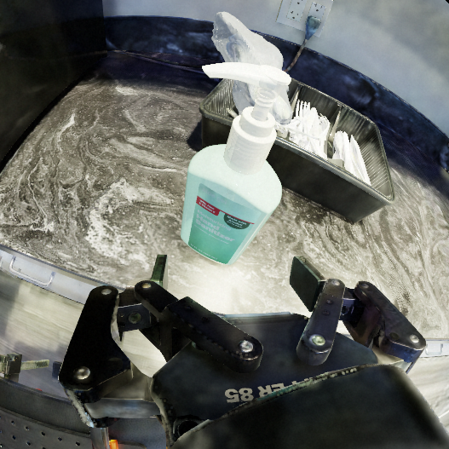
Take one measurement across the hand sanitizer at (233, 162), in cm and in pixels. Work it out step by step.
Real span ~ 5.9 cm
Endpoints: (191, 158), (272, 167)
Span in pixels = sqrt((272 - 191)**2 + (167 - 158)**2) = 81 px
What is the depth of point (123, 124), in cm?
35.8
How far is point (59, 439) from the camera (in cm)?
19.6
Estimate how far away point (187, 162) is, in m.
0.33
